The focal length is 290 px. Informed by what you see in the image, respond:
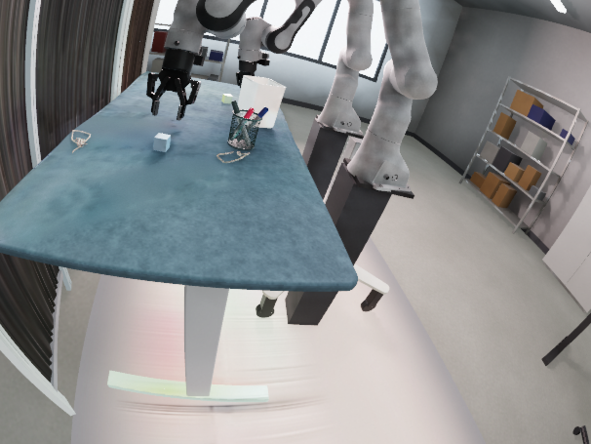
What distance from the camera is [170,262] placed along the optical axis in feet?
1.321

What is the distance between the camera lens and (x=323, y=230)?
585 mm

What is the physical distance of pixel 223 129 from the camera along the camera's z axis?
0.878 m

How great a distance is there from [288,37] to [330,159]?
1.951 ft

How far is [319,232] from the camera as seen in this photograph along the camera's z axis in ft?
1.889

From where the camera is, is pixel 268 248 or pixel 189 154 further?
pixel 189 154

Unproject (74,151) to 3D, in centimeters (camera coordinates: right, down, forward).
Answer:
(-53.1, -15.7, 53.6)

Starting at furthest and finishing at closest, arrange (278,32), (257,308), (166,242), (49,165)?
(257,308) > (278,32) > (49,165) > (166,242)

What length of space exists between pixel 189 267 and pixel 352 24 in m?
1.115

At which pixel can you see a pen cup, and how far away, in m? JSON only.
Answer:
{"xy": [239, 146], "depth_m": 0.790}

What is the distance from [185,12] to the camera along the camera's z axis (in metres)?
0.490

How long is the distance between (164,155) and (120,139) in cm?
15.4

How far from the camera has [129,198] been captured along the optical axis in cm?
48.1

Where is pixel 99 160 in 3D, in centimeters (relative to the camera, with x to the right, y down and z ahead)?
(-44.7, -13.2, 54.3)

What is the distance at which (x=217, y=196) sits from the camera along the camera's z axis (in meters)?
0.573

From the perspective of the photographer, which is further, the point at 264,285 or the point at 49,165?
the point at 49,165

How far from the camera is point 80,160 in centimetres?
51.8

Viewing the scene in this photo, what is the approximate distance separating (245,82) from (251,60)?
15.8 centimetres
